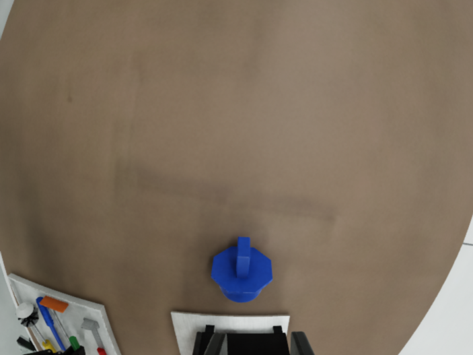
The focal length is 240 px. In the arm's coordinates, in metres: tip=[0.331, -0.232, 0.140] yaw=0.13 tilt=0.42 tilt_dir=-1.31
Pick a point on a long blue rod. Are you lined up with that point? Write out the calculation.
Long blue rod: pixel (46, 312)
Spot straight below the gripper: (249, 221)
Offset right in the picture ≈ -0.365 m
Offset up in the picture ≈ -0.175 m
Picture right, in the arm's axes = (cos(yaw), sin(yaw)) = (cos(0.13), sin(0.13)) = (0.992, 0.130)
Picture up, in the arm's axes = (-sin(yaw), cos(yaw)) = (-0.130, 0.992)
Move = offset right × picture right + offset up × picture up = -0.365 × (0.992, 0.130) + (-0.175) × (-0.130, 0.992) = (-0.339, -0.221) m
Goal = tip + move = (0.331, -0.232) + (-0.339, -0.221) = (-0.008, -0.453) m
Length of the move = √((-0.339)² + (-0.221)²) = 0.405 m
Lined up (within 0.02 m)? 0.405 ≥ 0.02, so no
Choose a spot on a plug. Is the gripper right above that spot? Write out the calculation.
Plug: pixel (255, 270)
Spot straight below the gripper: (249, 221)
Offset right in the picture ≈ 0.005 m
Offset up in the picture ≈ -0.042 m
Picture right, in the arm's axes = (cos(yaw), sin(yaw)) = (cos(0.13), sin(0.13)) = (0.992, 0.130)
Picture up, in the arm's axes = (-sin(yaw), cos(yaw)) = (-0.130, 0.992)
Move = offset right × picture right + offset up × picture up = 0.005 × (0.992, 0.130) + (-0.042) × (-0.130, 0.992) = (0.010, -0.041) m
Goal = tip + move = (0.331, -0.232) + (0.010, -0.041) = (0.341, -0.273) m
Length of the move = √(0.010² + (-0.041)²) = 0.042 m
Lined up (within 0.02 m)? 0.042 ≥ 0.02, so no
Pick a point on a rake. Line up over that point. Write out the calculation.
Rake: pixel (56, 303)
Spot straight below the gripper: (249, 221)
Offset right in the picture ≈ -0.322 m
Offset up in the picture ≈ -0.147 m
Picture right, in the arm's axes = (cos(yaw), sin(yaw)) = (cos(0.13), sin(0.13)) = (0.992, 0.130)
Picture up, in the arm's axes = (-sin(yaw), cos(yaw)) = (-0.130, 0.992)
Move = offset right × picture right + offset up × picture up = -0.322 × (0.992, 0.130) + (-0.147) × (-0.130, 0.992) = (-0.300, -0.188) m
Goal = tip + move = (0.331, -0.232) + (-0.300, -0.188) = (0.031, -0.420) m
Length of the move = √((-0.300)² + (-0.188)²) = 0.354 m
Lined up already (within 0.02 m)? 0.354 ≥ 0.02, so no
